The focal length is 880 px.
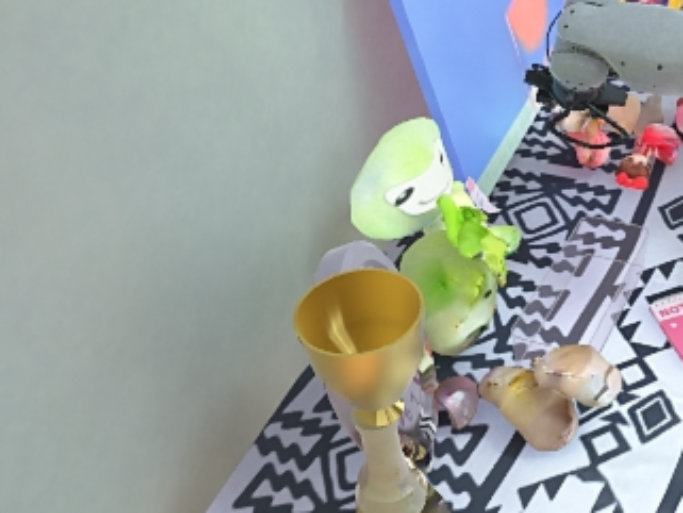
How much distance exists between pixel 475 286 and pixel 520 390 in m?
0.146

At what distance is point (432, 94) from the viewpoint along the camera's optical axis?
48.57 inches

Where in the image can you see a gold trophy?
(373, 333)

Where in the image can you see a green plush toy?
[409, 192]

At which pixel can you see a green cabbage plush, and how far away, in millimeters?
(447, 267), 1052 millimeters

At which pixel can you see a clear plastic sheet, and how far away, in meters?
[577, 284], 1.169 meters

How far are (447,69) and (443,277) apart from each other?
0.365 metres

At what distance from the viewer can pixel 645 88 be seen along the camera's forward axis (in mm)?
1046

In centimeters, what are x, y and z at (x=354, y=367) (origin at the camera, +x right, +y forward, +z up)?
(1.1, 68.5, -8.7)

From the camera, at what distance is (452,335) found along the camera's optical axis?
1037mm

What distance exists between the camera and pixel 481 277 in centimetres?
105.1

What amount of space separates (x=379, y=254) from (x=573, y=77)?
0.341 metres

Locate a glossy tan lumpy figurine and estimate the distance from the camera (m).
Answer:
(545,418), 0.945 m

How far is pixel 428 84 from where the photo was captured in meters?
1.226

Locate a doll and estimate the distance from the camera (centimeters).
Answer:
(632,177), 132.5 centimeters

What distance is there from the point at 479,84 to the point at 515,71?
14.4 cm

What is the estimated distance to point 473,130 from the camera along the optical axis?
4.344 ft

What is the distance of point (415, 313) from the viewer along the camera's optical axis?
73.6cm

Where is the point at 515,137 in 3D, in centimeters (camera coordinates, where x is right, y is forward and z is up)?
(29.1, 145.2, 19.7)

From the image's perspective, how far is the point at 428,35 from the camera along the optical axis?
1.223m
